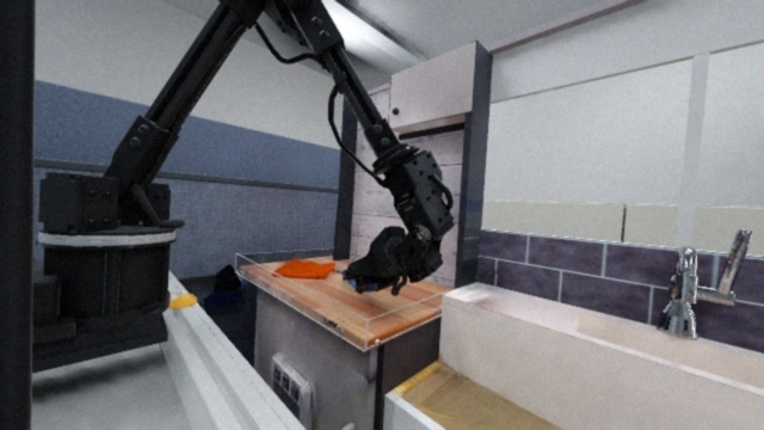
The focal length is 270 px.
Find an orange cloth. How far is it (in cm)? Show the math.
Position in the image: (315, 270)
Edge pixels: (278, 267), (330, 271)
Size in pixels = √((330 − 278)² + (271 − 267)²) = 52 px
Physical size ≈ 10.9 cm
Distance = focal length × physical size / size in pixels = 270 × 10.9 / 52 = 56.6 cm
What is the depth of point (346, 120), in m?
0.660
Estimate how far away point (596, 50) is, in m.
0.359
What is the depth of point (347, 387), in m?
0.338
